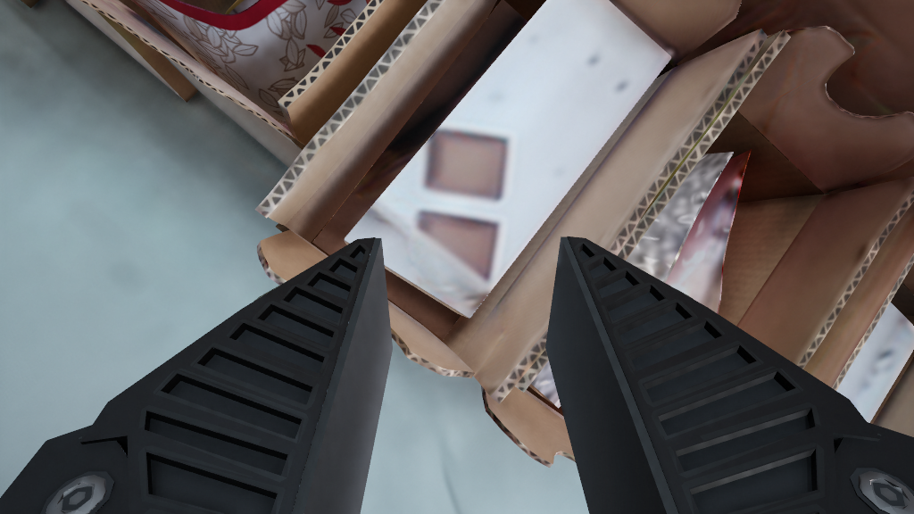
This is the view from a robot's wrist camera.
1. left or right to line up w/ the white box seen at (x=509, y=194)? Answer in a sentence.
Compared with the jaws, the white box seen at (x=509, y=194) is off to the right.
2. From fingertips to point (x=87, y=236), what's the distance? Answer in a sentence.
From the end effector fingertips to point (x=87, y=236) it is 353 millimeters.
3. how far ahead along the gripper direction is the white box seen at (x=509, y=194)
Answer in a sentence.
Along the gripper's pointing direction, the white box seen at (x=509, y=194) lies ahead of the fingertips by 140 millimeters.
4. What's the left-right separation from the fingertips to point (x=510, y=77)? Answer in a sentence.
The horizontal offset in the image from the tool tip to point (x=510, y=77) is 24 millimeters right.
5. Point (x=75, y=244), left of the hand or right of it? Answer in a sentence.
The lateral correction needed for point (x=75, y=244) is to the left.
6. Point (x=75, y=244): how far in front of the fingers, along the direction the hand points? Answer in a sentence.
The forward distance from the fingertips along the approach axis to point (x=75, y=244) is 205 millimeters.
7. In the direction the gripper is pointing, how far off is point (x=510, y=77)? Answer in a sentence.
The fingertips would draw level with point (x=510, y=77) after a forward move of 174 millimeters.
